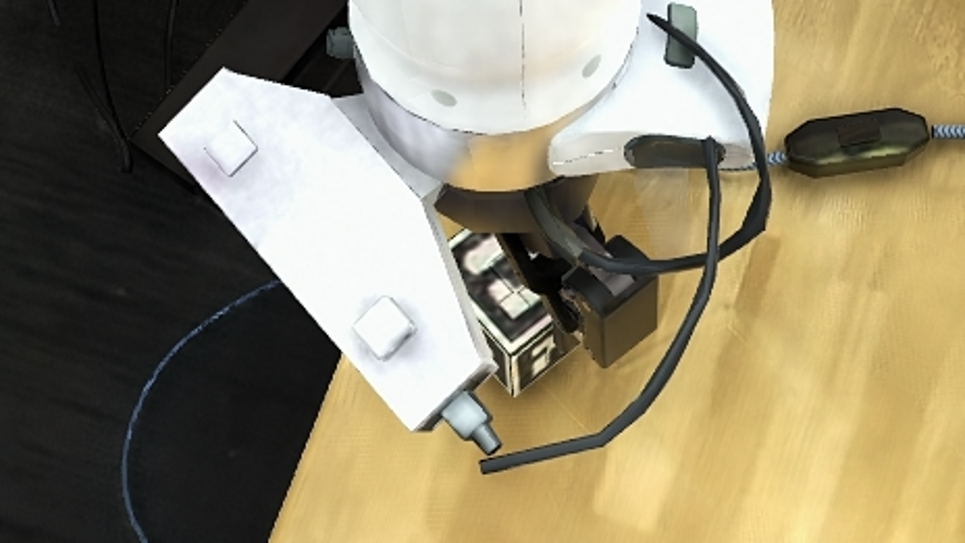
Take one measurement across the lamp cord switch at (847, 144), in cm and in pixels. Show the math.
Actual span: about 2.5 cm
Opposite edges: (843, 114), (851, 172)
Span in pixels = sqrt((851 - 843)^2 + (172 - 114)^2) = 59 px
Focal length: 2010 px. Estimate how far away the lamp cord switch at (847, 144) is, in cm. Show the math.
Depth = focal length * actual span / span in pixels = 2010 * 2.5 / 59 = 85.2 cm
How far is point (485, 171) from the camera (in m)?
0.62
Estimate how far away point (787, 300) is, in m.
0.85
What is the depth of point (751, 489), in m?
0.82
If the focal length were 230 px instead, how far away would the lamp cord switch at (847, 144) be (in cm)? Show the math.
Depth = focal length * actual span / span in pixels = 230 * 2.5 / 59 = 9.7 cm
